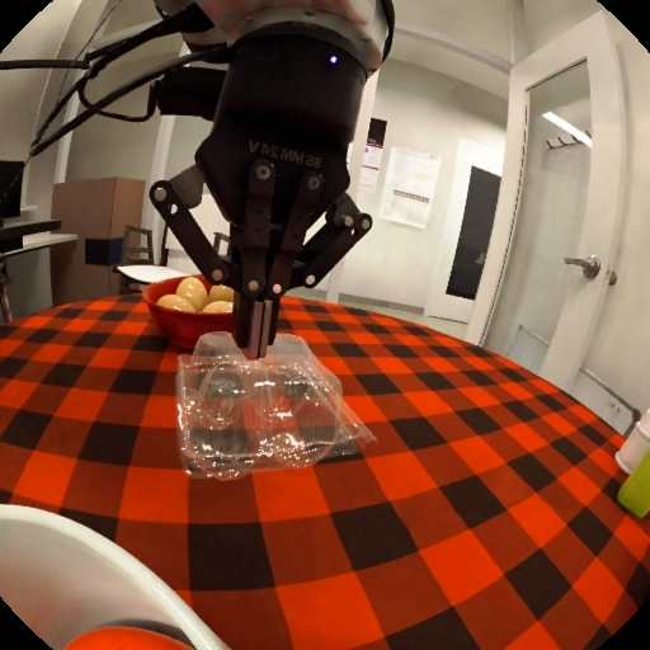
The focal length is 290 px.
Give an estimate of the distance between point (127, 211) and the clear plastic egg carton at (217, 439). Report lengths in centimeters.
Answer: Around 174.3 centimetres
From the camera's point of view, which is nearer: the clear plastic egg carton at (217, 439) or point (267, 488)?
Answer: The clear plastic egg carton at (217, 439)
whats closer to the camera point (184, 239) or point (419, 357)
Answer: Point (184, 239)
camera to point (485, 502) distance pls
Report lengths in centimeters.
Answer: Around 15.9 centimetres
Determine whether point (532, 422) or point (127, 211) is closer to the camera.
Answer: Point (532, 422)
